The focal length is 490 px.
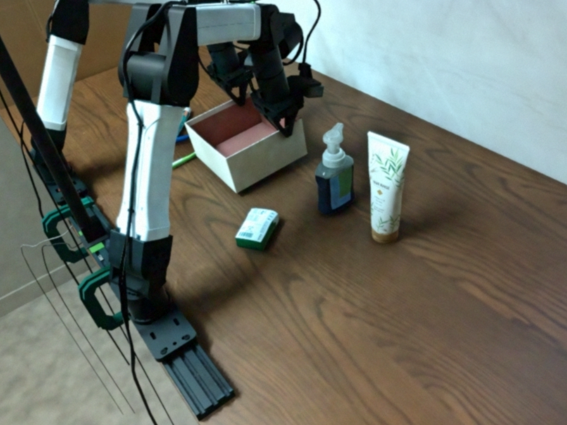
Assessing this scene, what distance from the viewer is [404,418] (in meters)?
0.647

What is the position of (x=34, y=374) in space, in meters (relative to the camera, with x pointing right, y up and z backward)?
(-0.836, -0.543, -1.647)

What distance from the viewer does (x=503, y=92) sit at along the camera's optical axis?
973 millimetres

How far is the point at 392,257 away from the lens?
0.864 m

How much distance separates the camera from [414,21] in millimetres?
1070

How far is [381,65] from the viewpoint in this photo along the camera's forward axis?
1.217 metres

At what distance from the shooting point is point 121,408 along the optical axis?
4.972ft

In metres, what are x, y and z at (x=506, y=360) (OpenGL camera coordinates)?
(0.317, -0.210, -0.692)

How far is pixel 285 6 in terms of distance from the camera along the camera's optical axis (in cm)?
142.5

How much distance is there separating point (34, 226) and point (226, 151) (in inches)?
39.40

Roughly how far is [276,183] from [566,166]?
0.573 m

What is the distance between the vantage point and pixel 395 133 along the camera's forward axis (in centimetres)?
115.6

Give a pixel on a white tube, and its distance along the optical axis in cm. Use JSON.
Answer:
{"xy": [383, 153], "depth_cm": 78.4}

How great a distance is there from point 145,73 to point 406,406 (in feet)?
1.868

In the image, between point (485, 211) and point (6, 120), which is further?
point (6, 120)

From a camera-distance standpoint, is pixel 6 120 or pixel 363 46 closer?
pixel 363 46

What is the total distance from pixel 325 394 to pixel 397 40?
32.34 inches

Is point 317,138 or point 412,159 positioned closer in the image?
point 412,159
